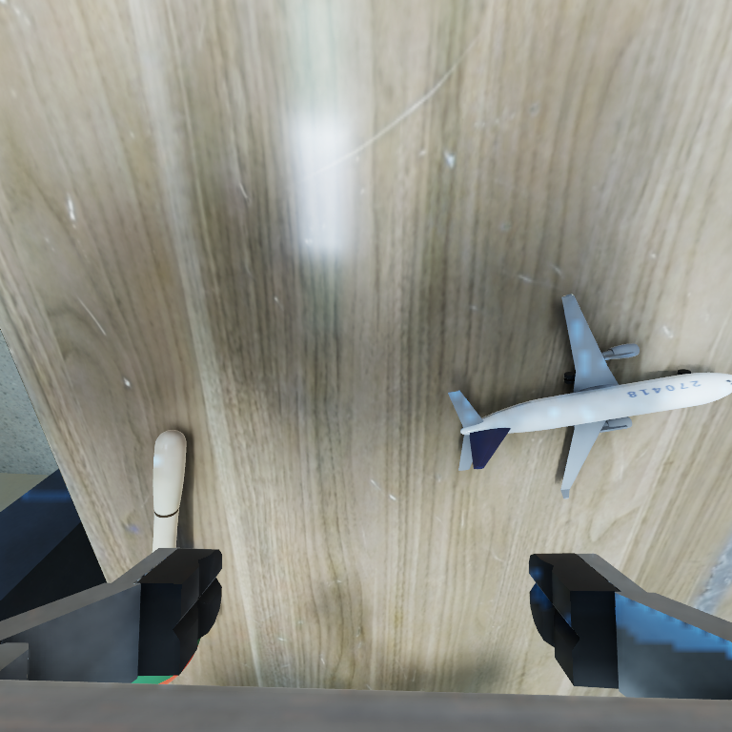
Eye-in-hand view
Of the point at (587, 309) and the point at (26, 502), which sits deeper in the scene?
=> Measured from the camera, the farther of the point at (587, 309) and the point at (26, 502) is the point at (26, 502).
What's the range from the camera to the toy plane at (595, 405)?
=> From where the picture was taken, the toy plane at (595, 405) is about 6.4in away.
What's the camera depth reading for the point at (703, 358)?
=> The camera is separated from the point at (703, 358) by 7.0in.
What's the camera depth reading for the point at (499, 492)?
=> From the look of it, the point at (499, 492) is 8.5in from the camera.
